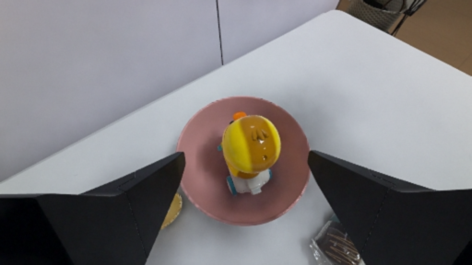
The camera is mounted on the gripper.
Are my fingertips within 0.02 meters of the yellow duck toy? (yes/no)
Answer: Yes
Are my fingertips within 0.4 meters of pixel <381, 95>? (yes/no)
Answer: Yes
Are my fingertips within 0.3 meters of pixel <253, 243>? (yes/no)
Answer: Yes
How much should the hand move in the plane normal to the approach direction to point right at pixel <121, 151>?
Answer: 0.189 meters left and 0.060 meters down
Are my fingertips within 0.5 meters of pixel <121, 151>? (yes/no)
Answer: Yes
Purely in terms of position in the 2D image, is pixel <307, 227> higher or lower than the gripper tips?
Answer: Lower
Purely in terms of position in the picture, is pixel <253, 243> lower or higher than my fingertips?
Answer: Lower
